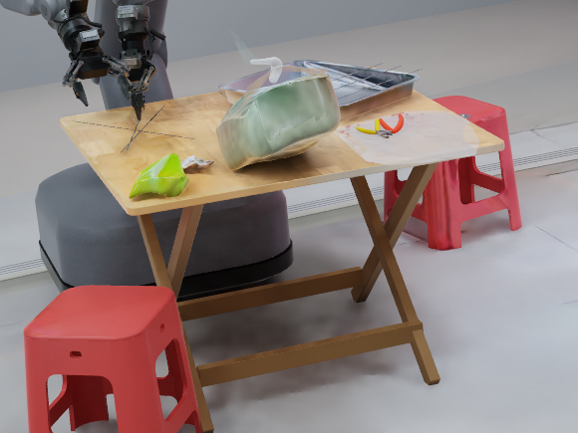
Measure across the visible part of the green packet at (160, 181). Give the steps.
Real span ≈ 11.7 cm
Endpoints: (128, 197), (183, 170)
Span in pixels = √((183 - 128)² + (197 - 170)²) = 61 px
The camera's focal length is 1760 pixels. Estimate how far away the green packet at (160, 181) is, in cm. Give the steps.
Depth = focal length · real span / span in pixels = 1760 · 11.7 / 61 = 337.6 cm
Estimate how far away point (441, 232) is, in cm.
452.1
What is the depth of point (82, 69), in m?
3.660
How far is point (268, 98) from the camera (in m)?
3.378
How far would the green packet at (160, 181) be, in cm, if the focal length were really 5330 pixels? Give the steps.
Depth = focal length · real span / span in pixels = 5330 · 11.7 / 61 = 1022.3 cm
